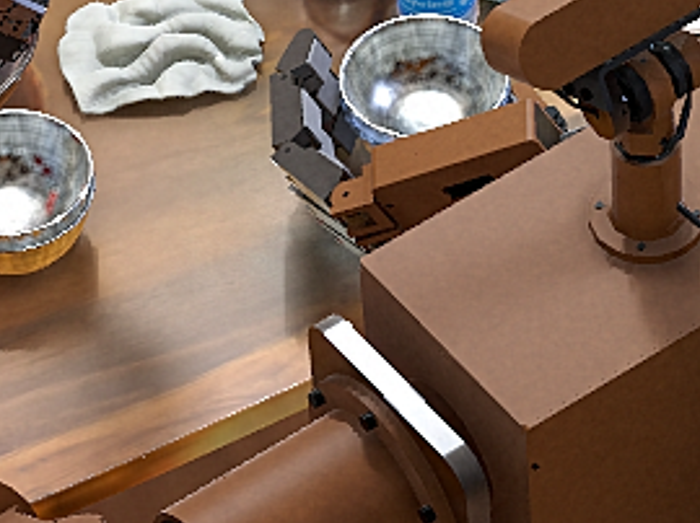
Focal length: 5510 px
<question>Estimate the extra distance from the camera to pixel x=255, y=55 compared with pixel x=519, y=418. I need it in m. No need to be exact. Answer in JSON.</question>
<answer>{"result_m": 0.9}</answer>
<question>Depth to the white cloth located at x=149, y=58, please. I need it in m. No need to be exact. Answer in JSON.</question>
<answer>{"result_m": 3.9}</answer>
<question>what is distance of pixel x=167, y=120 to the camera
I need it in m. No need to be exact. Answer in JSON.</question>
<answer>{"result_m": 3.9}</answer>
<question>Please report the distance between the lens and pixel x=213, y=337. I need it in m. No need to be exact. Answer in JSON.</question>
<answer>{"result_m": 3.8}</answer>
